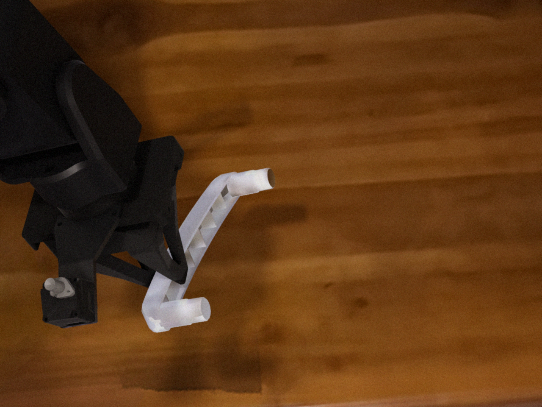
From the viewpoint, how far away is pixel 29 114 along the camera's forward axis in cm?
84.9

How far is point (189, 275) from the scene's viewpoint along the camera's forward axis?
1026 mm

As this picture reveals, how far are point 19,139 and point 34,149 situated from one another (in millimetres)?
14

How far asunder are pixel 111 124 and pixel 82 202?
0.051 meters

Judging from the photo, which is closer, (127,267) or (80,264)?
(80,264)

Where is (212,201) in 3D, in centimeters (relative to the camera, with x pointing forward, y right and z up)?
(107.6, -4.3, 0.1)

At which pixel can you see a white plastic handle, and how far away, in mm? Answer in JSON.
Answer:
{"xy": [162, 295], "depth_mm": 976}

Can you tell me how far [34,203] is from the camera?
37.83 inches

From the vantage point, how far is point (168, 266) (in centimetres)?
97.0

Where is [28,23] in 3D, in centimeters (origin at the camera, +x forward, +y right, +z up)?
(84.6, -13.9, 10.3)

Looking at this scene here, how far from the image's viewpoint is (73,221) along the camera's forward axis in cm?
92.7

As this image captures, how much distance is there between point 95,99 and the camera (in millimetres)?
882

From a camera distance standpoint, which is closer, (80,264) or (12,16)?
(12,16)

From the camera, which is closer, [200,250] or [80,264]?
[80,264]

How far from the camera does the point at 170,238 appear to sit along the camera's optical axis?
3.251 feet

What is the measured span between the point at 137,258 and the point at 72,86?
137 millimetres

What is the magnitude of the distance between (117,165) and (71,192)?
0.107ft

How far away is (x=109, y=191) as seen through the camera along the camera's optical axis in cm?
90.0
